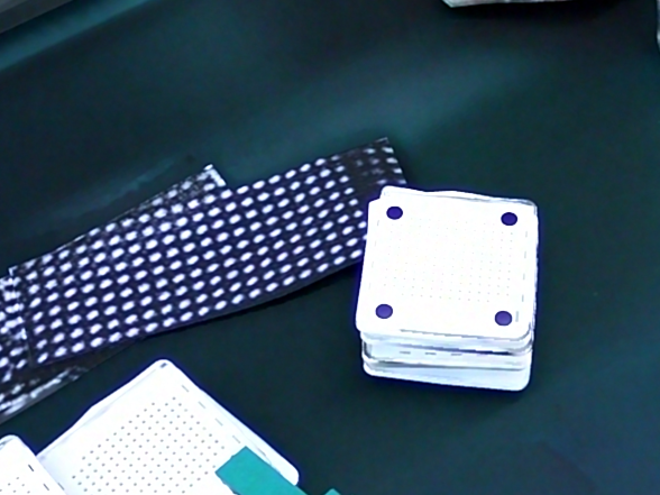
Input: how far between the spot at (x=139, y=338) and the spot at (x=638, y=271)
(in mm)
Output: 378 millimeters
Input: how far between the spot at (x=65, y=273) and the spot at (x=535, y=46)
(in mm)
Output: 441 millimeters
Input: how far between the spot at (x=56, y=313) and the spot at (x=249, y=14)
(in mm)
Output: 341 millimeters
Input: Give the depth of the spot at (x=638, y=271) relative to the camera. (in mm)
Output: 1026 millimeters
